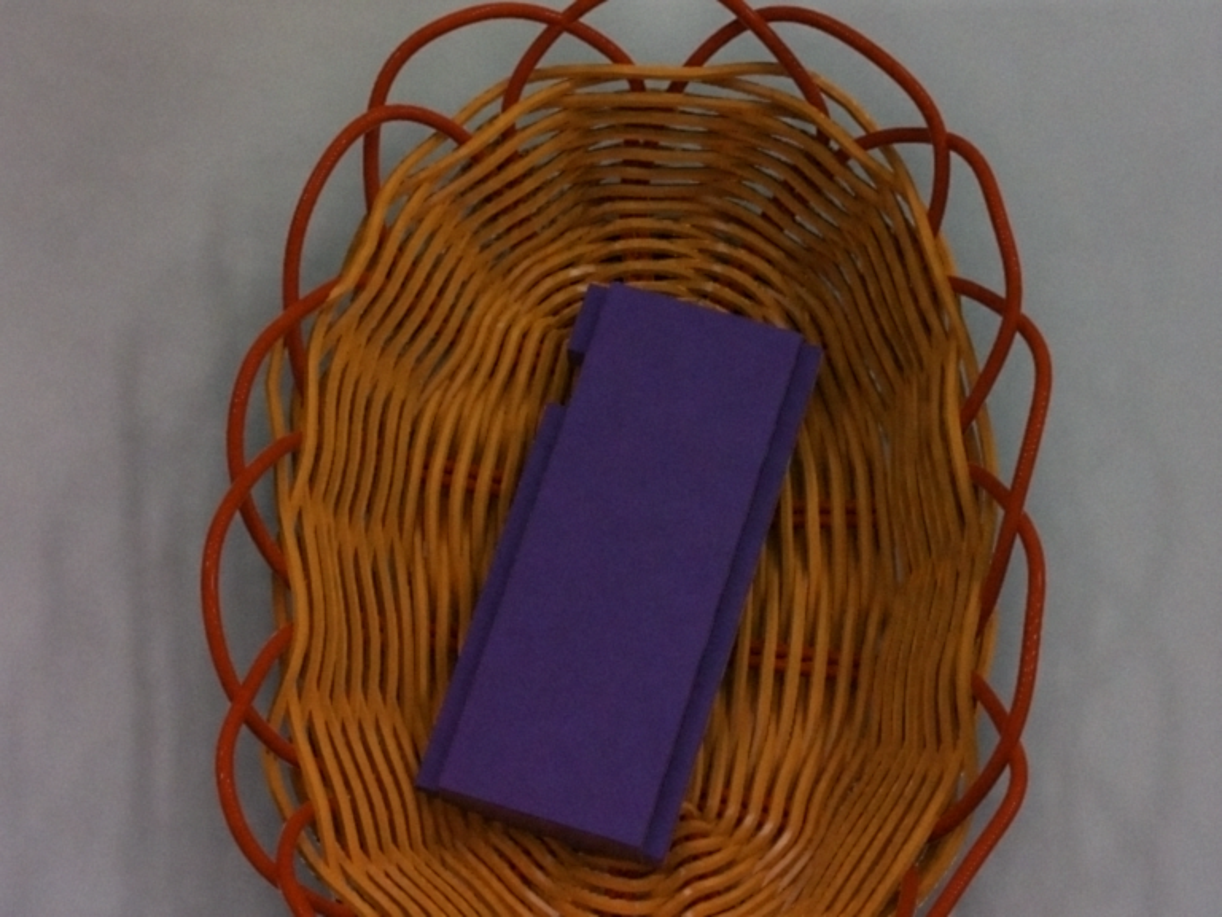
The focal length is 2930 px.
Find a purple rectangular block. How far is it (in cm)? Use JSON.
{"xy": [611, 472], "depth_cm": 45.7}
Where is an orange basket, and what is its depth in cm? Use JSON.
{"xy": [791, 858], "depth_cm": 44.5}
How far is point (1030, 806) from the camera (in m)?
0.454
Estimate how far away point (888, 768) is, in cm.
44.5
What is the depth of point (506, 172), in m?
0.473
